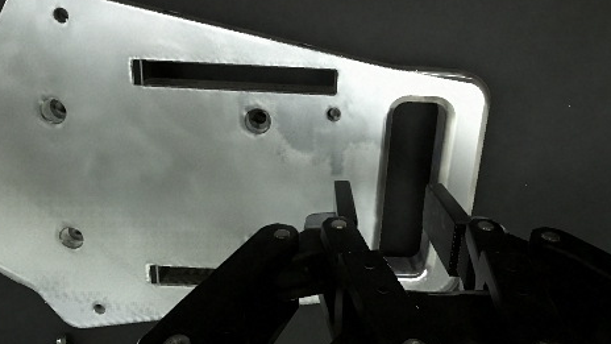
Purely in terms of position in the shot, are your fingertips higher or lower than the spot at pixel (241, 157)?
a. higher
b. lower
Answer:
b
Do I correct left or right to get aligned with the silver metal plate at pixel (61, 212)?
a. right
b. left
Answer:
b
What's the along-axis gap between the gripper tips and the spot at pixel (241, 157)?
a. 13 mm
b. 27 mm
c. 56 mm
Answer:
b
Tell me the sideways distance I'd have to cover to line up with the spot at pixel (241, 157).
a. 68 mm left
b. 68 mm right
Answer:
a
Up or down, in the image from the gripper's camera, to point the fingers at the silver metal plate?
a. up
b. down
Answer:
b
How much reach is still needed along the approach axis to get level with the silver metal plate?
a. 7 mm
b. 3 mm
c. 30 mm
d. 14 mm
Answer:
c
